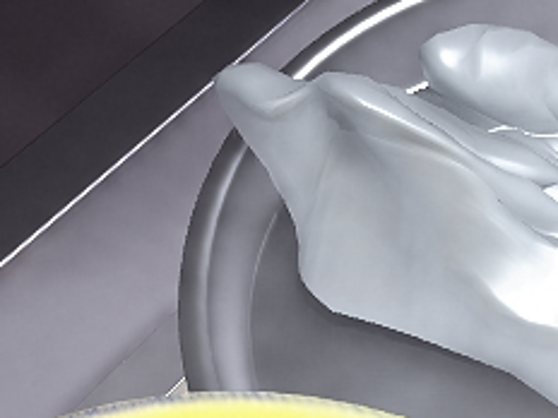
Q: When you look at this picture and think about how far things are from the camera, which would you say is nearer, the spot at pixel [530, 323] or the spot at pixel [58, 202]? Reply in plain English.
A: Between the spot at pixel [58, 202] and the spot at pixel [530, 323], the nearer to the camera turns out to be the spot at pixel [530, 323].
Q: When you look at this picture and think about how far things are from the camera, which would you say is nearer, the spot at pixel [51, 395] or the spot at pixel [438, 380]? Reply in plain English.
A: Between the spot at pixel [438, 380] and the spot at pixel [51, 395], the nearer to the camera turns out to be the spot at pixel [438, 380].
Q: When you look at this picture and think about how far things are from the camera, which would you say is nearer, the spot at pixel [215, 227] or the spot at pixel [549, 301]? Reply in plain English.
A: Between the spot at pixel [549, 301] and the spot at pixel [215, 227], the nearer to the camera turns out to be the spot at pixel [549, 301].
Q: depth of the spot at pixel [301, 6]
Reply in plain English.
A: The scene depth at the spot at pixel [301, 6] is 18.6 inches.
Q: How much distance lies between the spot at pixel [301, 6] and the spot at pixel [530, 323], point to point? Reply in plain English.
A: Between the spot at pixel [301, 6] and the spot at pixel [530, 323], the distance is 6.9 inches.
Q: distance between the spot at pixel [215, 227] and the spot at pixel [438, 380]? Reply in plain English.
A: The distance separating the spot at pixel [215, 227] and the spot at pixel [438, 380] is roughly 3.1 inches.
